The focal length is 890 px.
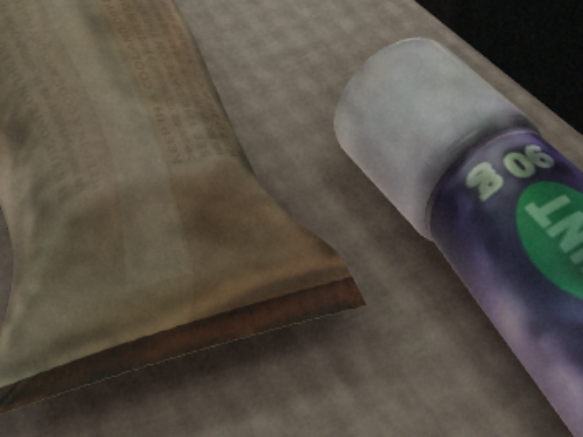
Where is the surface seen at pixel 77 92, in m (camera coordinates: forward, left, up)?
(0.202, 0.048, 0.029)

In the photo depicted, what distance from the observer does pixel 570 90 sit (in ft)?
1.590

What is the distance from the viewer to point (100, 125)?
0.193 metres

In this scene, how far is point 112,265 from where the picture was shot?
6.85 inches

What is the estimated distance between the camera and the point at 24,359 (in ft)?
0.557

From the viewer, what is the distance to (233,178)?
0.181m

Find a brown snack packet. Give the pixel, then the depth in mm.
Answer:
(103, 42), 215 mm

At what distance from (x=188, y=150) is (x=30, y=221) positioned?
0.114 ft

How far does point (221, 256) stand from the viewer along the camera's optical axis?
17.7cm

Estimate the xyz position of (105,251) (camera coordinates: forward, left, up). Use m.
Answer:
(0.174, 0.036, -0.006)

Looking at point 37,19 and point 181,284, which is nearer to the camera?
point 181,284

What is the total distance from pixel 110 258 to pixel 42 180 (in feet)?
0.085

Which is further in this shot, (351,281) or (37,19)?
(37,19)

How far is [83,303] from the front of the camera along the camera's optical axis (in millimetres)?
173

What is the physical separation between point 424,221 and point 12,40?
0.376ft

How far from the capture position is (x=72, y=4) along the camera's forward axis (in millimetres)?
229

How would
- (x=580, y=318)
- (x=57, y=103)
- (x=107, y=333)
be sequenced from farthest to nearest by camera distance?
(x=57, y=103) > (x=107, y=333) > (x=580, y=318)

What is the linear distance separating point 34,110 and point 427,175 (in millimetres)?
91
